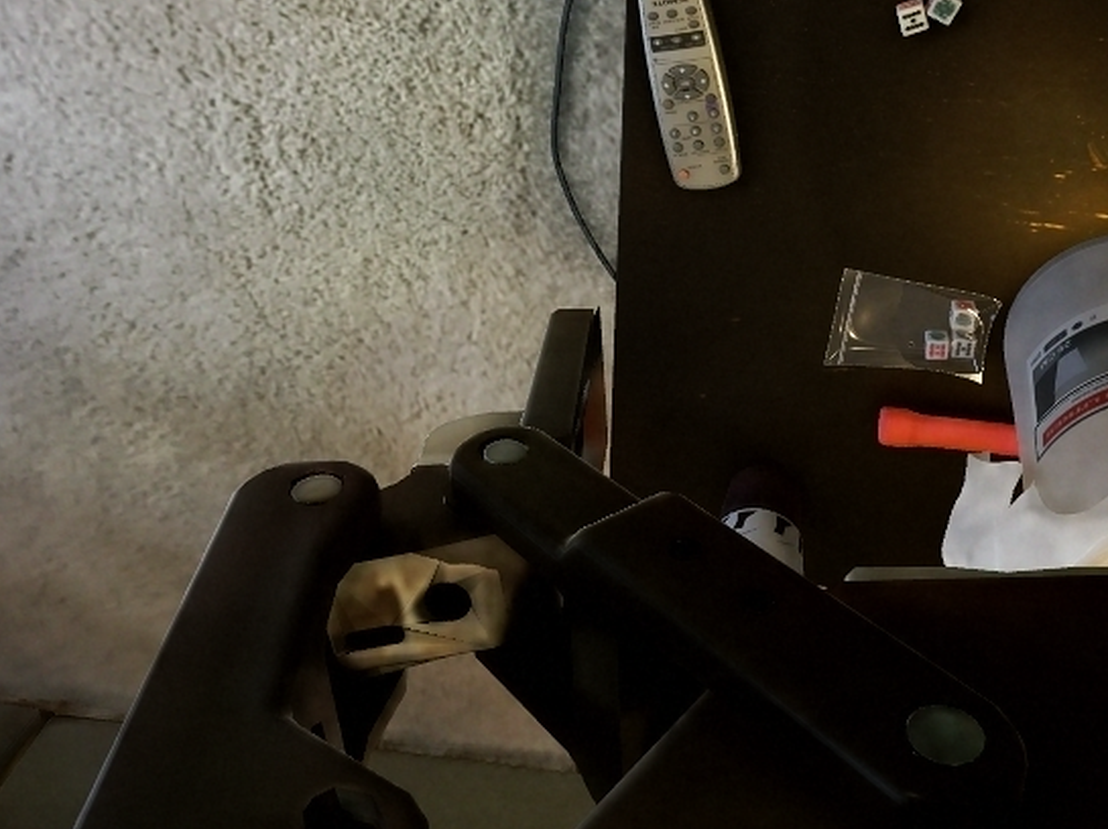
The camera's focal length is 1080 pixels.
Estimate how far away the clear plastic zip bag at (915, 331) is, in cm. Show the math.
Actual size ≈ 11.1 cm
Opposite edges: (833, 316), (985, 345)
Size in the image = √((985 − 833)² + (345 − 316)²) = 155 px
Depth = focal length × actual size / size in the image = 1080 × 11.1 / 155 = 77.3 cm
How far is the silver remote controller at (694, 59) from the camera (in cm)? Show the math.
Actual size ≈ 4.8 cm
Opposite edges: (648, 69), (723, 54)
Size in the image = √((723 − 648)² + (69 − 54)²) = 76 px
Depth = focal length × actual size / size in the image = 1080 × 4.8 / 76 = 68.2 cm
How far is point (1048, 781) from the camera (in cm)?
7.7
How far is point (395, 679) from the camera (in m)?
0.12
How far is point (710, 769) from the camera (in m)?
0.08
